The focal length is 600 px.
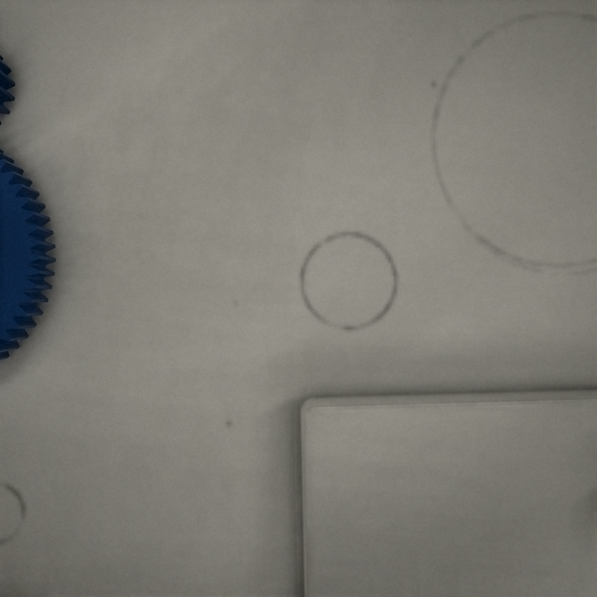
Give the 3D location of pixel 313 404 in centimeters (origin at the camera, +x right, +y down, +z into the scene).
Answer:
(0.3, 2.3, 13.1)

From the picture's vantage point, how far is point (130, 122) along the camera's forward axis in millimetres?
142

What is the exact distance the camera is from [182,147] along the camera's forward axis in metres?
0.14

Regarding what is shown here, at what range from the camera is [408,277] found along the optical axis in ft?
0.47

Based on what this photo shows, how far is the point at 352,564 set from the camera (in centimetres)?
13.0

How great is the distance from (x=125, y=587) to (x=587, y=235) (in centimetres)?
14.0

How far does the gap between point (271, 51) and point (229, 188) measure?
0.03 metres

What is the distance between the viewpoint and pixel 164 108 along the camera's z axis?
14.2cm

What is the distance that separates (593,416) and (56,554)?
0.13 m

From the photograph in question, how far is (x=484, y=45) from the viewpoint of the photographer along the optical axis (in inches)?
5.72

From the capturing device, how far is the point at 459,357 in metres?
0.14

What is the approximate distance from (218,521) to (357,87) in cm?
10.9

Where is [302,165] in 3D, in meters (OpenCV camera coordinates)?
(0.001, -0.032, 0.143)

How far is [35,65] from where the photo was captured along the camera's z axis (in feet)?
0.46

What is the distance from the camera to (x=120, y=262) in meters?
0.14

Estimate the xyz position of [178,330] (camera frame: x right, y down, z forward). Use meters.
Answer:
(-0.029, 0.008, 0.142)

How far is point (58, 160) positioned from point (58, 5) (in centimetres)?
3.7

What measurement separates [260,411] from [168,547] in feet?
0.13
